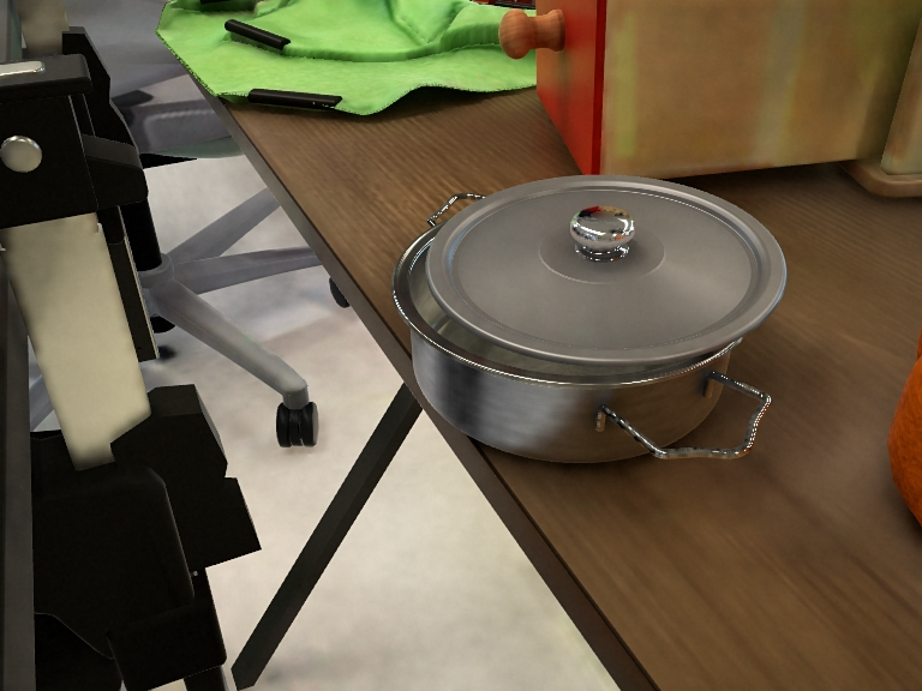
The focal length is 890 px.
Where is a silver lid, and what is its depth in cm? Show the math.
Position in the image: (644, 271)
Edges: (424, 271), (787, 271)
Size in the image = 787 - 424 = 363 px
Real size ≈ 9.7 cm
Depth = focal length * real size / size in the image = 890 * 9.7 / 363 = 23.8 cm
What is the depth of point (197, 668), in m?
0.241
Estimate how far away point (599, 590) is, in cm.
19.5
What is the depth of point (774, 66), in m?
0.334
